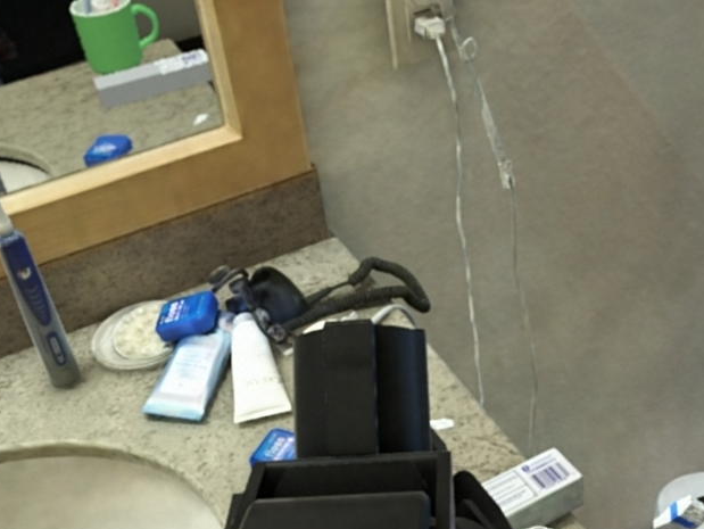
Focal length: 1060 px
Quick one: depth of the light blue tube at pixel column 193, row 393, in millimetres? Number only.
879
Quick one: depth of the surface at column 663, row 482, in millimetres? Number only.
1581
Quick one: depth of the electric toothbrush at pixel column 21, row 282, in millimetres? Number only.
857
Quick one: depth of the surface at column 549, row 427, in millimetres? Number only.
1391
